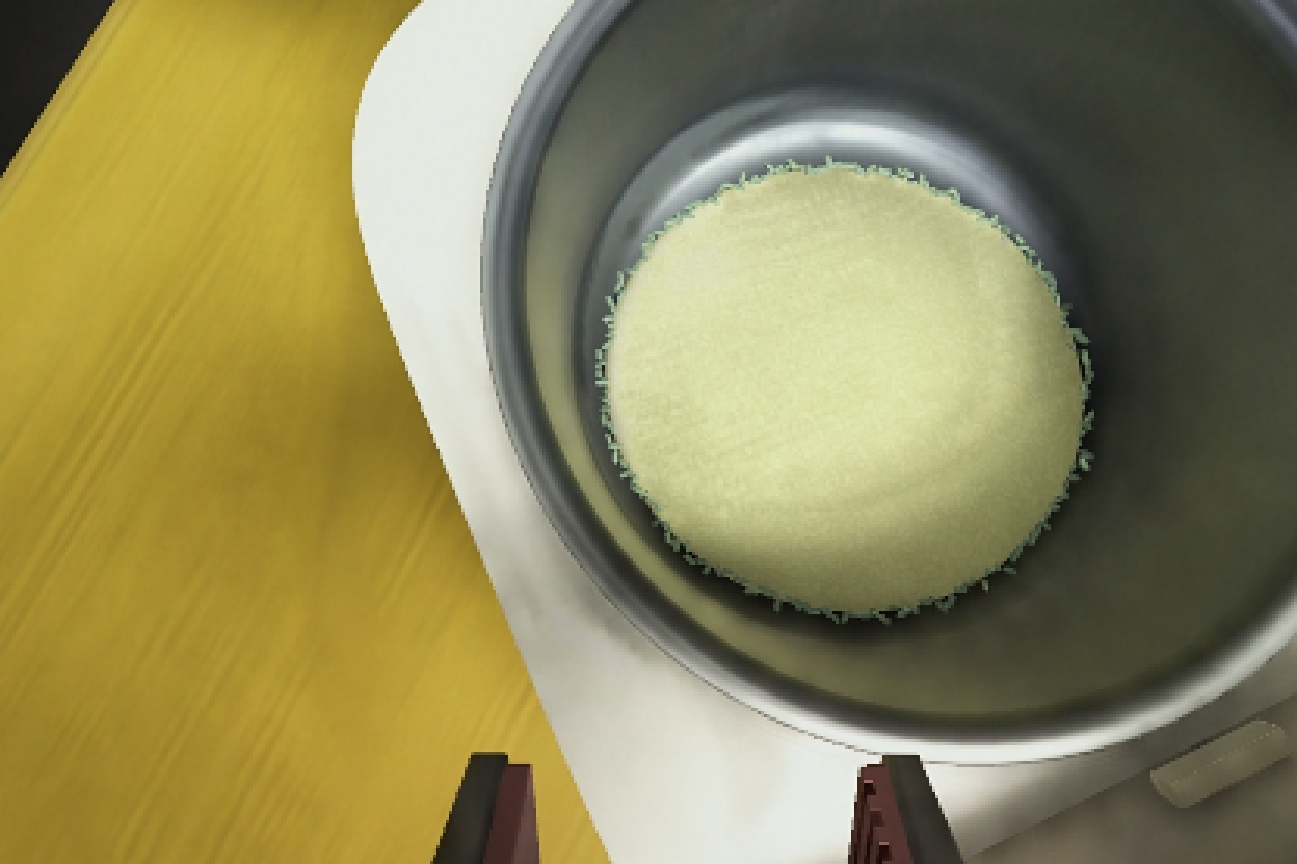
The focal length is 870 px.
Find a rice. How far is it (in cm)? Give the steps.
Position in the image: (784, 453)
Edge pixels: (720, 187), (969, 586)
Size in the image = sqrt((969 - 720)**2 + (586 - 187)**2) = 470 px
True size ~ 15.9 cm
Distance = focal length * true size / size in the image = 870 * 15.9 / 470 = 29.4 cm
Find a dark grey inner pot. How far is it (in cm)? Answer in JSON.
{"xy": [1152, 207], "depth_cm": 26.3}
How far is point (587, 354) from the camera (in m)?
0.295
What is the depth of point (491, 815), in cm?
9.4
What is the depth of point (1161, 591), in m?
0.217
